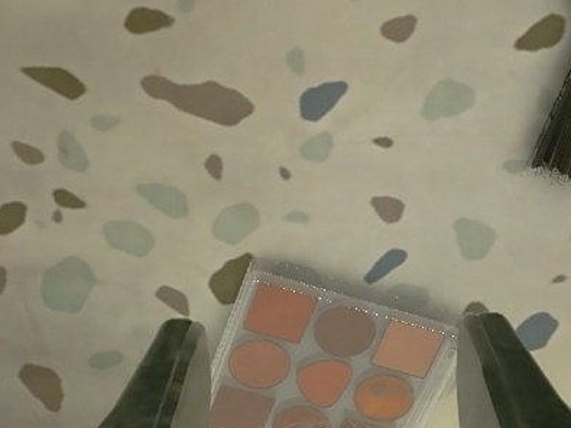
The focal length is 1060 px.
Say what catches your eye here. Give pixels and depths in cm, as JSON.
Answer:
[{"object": "square clear palette", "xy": [321, 399], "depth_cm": 33.1}]

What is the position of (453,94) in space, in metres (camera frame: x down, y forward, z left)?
(-0.033, 0.291, -0.046)

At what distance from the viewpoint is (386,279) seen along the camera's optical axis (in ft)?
1.058

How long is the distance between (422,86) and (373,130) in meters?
0.019

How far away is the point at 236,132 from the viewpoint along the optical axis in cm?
29.8

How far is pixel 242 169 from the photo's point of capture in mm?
304

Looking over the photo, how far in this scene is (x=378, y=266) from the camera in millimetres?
320

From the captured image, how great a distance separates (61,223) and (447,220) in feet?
0.371

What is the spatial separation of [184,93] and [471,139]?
81mm

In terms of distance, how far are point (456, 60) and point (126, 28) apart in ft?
0.292

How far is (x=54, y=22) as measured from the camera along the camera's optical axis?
28.3cm

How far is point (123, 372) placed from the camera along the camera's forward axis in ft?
1.126

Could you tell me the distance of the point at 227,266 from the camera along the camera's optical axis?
32.2cm

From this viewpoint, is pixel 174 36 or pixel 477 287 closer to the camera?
pixel 174 36

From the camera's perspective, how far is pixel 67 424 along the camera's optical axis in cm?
35.5

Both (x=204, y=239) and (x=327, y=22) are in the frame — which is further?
(x=204, y=239)

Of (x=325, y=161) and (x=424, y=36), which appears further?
(x=325, y=161)

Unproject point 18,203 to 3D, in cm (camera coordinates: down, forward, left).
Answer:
(-0.3, 31.2, 7.7)
